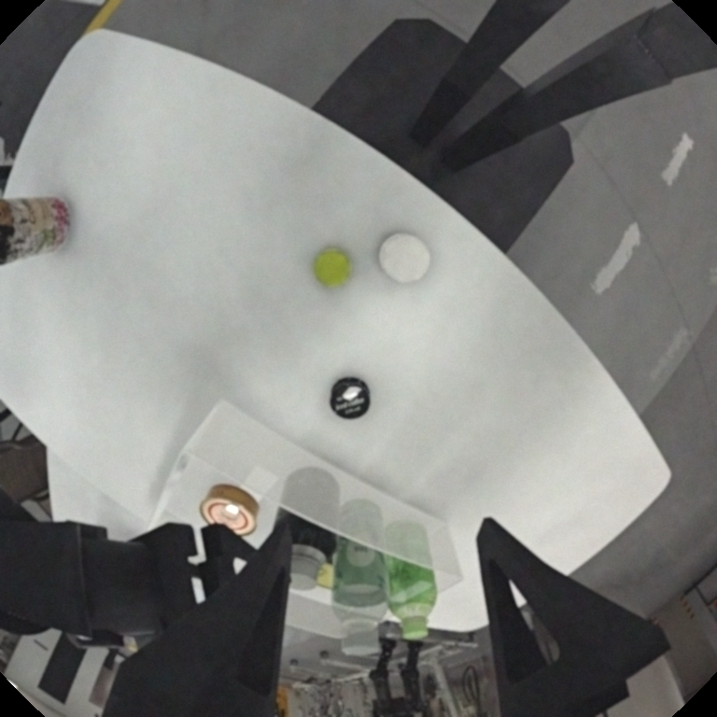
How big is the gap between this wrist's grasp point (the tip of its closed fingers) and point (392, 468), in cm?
25.7

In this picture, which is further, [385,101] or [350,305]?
[385,101]

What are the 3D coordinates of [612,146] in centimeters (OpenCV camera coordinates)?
(96.0, -80.1, 78.5)

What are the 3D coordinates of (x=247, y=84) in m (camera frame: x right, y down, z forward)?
(-0.095, -0.235, 0.201)

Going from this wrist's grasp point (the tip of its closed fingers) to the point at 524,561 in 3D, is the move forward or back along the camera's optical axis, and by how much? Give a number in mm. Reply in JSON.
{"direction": "back", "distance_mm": 33}

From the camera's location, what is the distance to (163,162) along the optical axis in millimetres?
225

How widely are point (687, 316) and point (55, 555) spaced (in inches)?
79.82

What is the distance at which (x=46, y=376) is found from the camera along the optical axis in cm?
31.2

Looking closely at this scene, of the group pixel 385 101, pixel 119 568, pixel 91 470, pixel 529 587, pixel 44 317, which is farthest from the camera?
pixel 385 101

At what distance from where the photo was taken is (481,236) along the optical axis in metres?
0.26

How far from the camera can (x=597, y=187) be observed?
2.819ft

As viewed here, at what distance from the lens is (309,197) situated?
0.24 metres

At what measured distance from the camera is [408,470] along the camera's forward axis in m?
0.35

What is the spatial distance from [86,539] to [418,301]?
293mm

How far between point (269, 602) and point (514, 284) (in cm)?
29.4

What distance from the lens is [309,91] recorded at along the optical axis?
0.78 metres

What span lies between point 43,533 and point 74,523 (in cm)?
1.8

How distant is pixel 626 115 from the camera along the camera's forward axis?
2.360 ft

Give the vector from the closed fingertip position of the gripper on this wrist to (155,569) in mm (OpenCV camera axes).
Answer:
(-117, 49, 20)

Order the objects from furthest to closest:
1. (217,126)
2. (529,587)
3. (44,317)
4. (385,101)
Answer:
(385,101) → (44,317) → (217,126) → (529,587)

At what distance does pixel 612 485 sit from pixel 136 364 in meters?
0.68

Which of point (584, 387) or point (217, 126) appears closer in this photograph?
point (217, 126)

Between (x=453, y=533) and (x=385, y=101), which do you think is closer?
(x=453, y=533)

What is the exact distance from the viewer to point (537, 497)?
0.38 meters

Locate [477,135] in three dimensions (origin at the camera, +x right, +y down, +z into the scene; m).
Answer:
(0.198, -0.370, 0.433)

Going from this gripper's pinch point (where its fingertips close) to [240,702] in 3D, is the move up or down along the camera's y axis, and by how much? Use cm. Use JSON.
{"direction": "down", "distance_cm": 1.7}

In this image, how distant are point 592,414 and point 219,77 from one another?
53.6 centimetres
